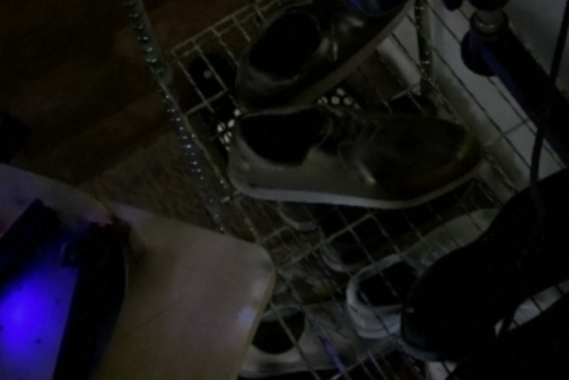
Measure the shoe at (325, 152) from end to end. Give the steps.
Actual size ≈ 28.4 cm
Opposite edges: (229, 146), (481, 164)
Size in the image = √((481 - 229)² + (164 - 146)²) = 253 px
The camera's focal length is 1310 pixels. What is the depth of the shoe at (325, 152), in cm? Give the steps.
Depth = focal length × actual size / size in the image = 1310 × 28.4 / 253 = 147.1 cm
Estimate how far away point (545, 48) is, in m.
1.628
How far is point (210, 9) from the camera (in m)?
2.402
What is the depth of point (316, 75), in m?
1.546
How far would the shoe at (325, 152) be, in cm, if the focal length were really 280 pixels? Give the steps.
Depth = focal length × actual size / size in the image = 280 × 28.4 / 253 = 31.4 cm
